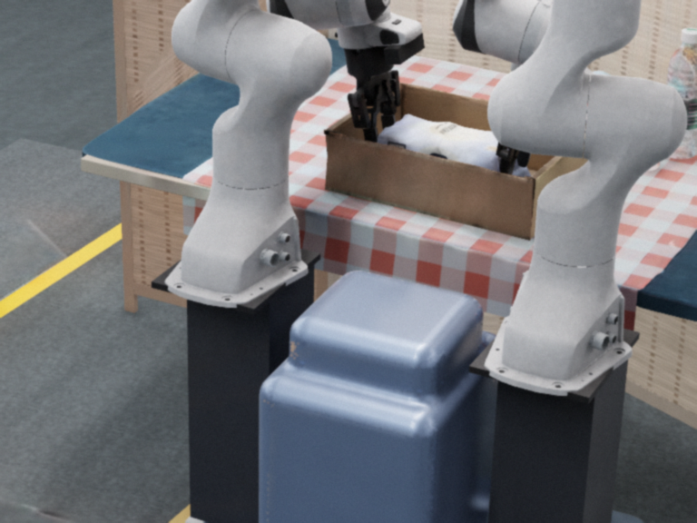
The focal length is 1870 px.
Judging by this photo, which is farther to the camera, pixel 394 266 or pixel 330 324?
pixel 394 266

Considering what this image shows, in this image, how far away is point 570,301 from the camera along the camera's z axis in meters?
2.48

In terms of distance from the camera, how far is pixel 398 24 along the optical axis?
2920 mm

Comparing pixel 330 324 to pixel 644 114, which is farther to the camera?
pixel 330 324

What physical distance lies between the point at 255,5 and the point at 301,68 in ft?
0.48

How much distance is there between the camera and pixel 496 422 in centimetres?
261.3

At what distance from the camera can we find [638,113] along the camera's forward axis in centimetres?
238.0

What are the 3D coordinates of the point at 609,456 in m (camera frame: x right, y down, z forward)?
(0.371, 0.277, 2.667)

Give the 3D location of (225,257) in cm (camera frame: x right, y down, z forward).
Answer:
(-17.4, -0.6, 265.3)

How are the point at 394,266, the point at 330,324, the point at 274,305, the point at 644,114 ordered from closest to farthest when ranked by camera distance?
the point at 644,114 < the point at 330,324 < the point at 274,305 < the point at 394,266

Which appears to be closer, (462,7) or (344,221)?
(462,7)

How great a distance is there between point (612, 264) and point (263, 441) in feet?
1.77

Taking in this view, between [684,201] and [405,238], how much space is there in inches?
18.81

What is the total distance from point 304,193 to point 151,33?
3.239 feet

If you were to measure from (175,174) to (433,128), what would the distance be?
0.43m

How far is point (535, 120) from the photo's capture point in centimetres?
239.8

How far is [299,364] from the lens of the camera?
2.58 metres

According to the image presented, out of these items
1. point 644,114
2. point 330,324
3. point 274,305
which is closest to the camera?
point 644,114

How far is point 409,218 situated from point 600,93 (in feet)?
1.99

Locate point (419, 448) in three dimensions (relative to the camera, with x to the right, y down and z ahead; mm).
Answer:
(95, 249, 2494)

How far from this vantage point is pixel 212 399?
283.6 centimetres

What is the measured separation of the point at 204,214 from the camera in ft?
8.87

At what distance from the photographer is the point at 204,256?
2.66m
